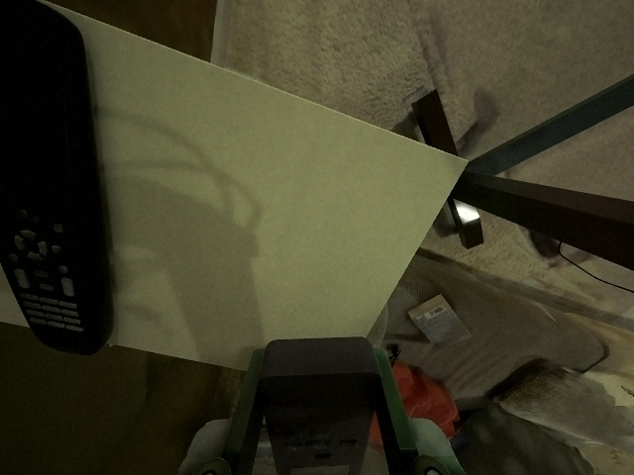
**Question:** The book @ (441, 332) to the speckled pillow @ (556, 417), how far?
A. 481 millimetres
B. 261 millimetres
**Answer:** A. 481 millimetres

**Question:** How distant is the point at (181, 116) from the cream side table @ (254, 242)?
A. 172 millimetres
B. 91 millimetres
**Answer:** B. 91 millimetres

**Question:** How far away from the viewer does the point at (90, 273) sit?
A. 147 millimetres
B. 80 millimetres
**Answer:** A. 147 millimetres

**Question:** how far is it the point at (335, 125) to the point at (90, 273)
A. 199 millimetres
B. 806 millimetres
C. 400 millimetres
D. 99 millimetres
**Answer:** A. 199 millimetres

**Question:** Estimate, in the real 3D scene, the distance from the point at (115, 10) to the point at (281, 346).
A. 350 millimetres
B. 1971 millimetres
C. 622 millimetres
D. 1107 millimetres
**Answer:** C. 622 millimetres

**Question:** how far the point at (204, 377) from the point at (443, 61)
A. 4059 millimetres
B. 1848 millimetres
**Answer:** B. 1848 millimetres

